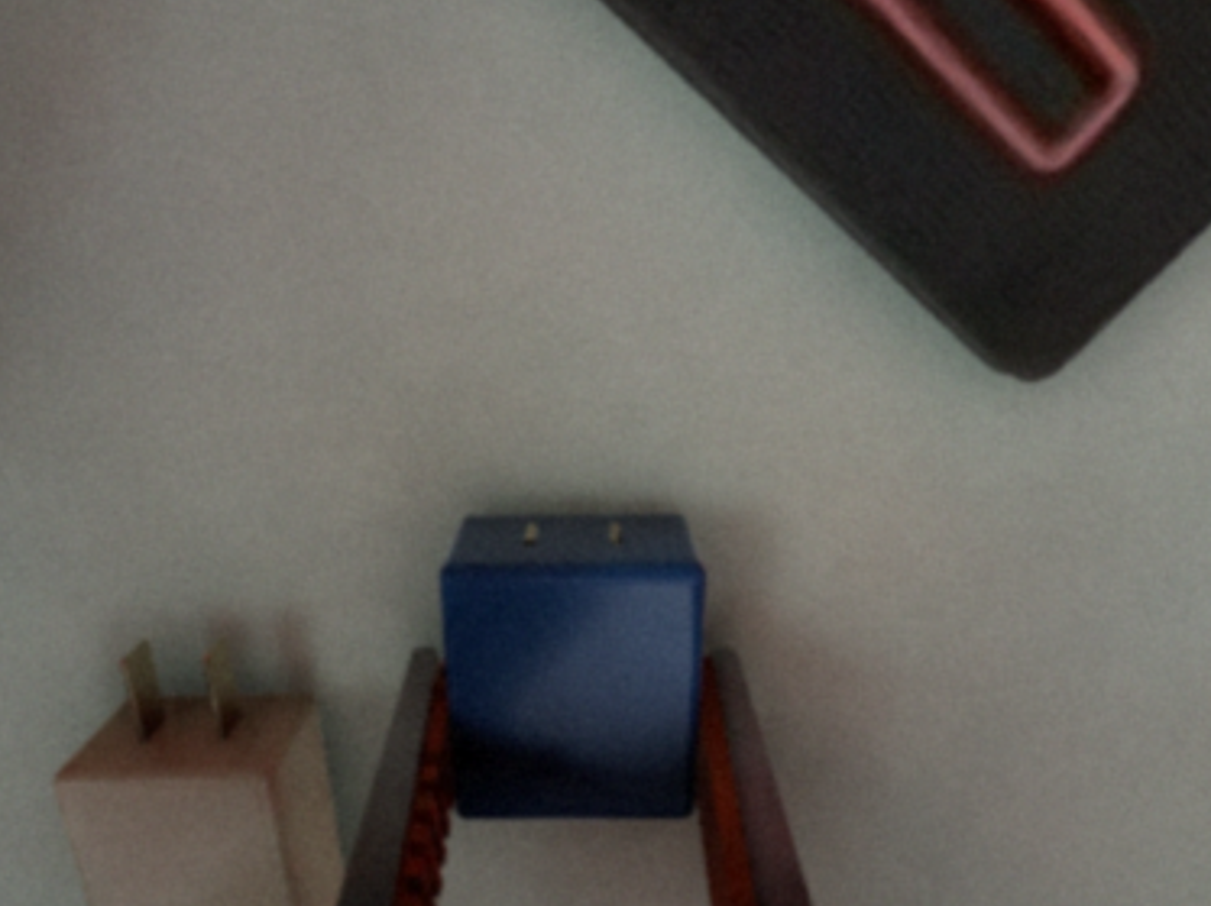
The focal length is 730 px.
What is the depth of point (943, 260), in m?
0.10
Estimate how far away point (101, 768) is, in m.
0.11
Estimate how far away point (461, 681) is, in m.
0.10
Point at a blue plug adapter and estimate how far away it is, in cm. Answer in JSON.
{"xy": [552, 687], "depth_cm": 10.4}
